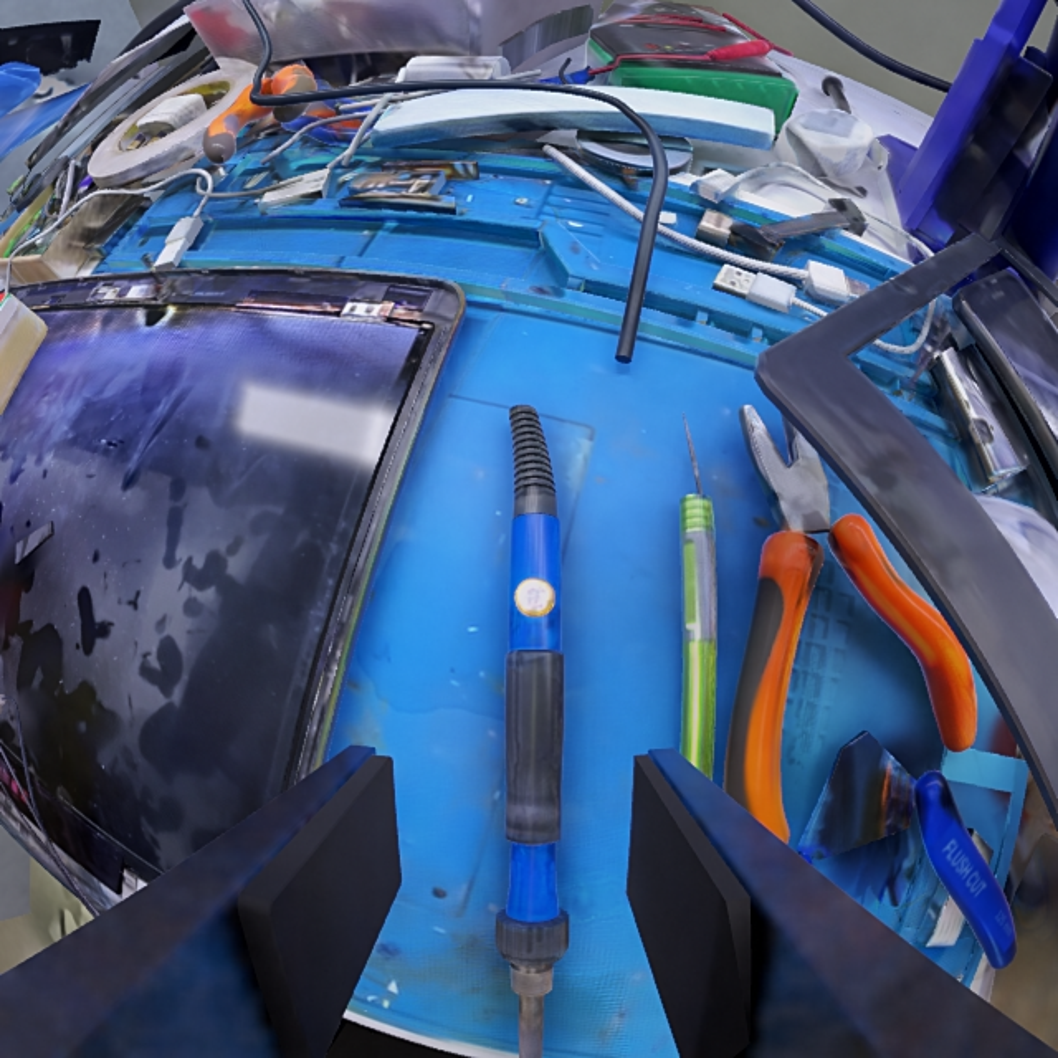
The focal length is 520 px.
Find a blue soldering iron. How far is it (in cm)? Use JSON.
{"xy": [533, 695], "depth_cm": 11.1}
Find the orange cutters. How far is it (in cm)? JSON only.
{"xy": [751, 710], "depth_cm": 10.9}
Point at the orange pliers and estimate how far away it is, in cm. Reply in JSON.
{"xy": [219, 136], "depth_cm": 14.4}
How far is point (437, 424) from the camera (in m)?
0.15
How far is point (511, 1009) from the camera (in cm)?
9.7
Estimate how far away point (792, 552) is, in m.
0.12
